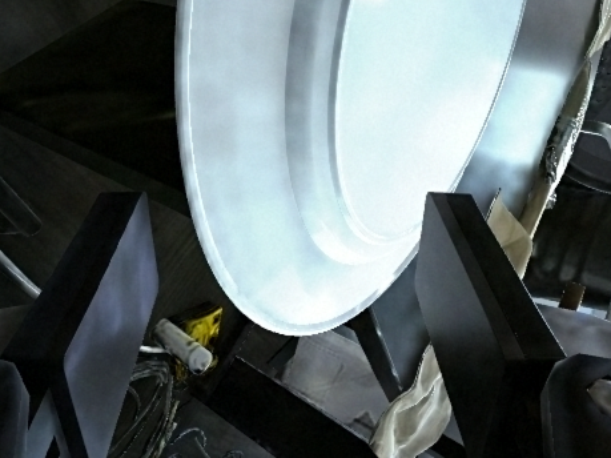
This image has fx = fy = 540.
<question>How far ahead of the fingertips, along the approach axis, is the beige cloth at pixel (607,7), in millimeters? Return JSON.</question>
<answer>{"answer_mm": 346}</answer>
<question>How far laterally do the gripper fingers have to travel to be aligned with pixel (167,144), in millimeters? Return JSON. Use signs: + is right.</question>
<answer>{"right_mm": -113}</answer>
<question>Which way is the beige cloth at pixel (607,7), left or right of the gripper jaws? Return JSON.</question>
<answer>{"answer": "right"}</answer>
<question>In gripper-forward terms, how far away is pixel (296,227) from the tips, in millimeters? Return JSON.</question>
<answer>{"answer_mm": 22}</answer>
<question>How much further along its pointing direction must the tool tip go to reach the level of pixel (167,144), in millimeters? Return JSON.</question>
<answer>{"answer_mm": 379}</answer>
